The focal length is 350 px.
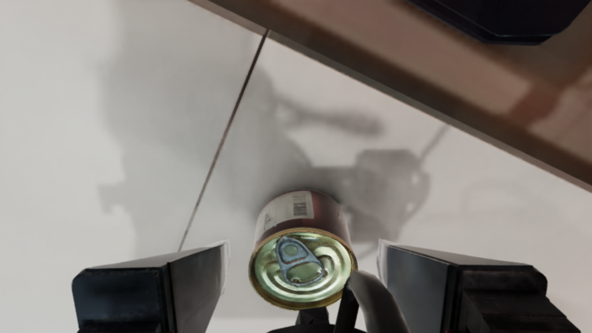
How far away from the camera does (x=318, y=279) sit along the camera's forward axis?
0.588 ft

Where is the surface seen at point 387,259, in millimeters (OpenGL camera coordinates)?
(44, -45, -169)

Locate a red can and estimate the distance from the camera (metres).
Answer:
[284, 257], 0.173 metres

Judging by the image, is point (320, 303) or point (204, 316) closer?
point (204, 316)

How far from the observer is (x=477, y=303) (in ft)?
0.340

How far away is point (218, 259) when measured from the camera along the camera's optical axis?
0.534 feet

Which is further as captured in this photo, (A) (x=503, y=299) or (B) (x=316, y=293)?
(B) (x=316, y=293)

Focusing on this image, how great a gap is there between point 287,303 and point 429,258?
90mm

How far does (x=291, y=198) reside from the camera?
188mm

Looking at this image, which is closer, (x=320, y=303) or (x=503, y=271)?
(x=503, y=271)

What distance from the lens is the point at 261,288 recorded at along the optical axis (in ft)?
0.602

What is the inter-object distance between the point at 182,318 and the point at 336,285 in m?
0.085

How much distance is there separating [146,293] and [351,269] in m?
0.102

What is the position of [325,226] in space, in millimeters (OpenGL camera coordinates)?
(14, -29, -169)

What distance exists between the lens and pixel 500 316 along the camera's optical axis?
98 millimetres

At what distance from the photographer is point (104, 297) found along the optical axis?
11.1 centimetres

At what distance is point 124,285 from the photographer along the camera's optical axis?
0.110 m

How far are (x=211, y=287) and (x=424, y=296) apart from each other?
0.288 feet
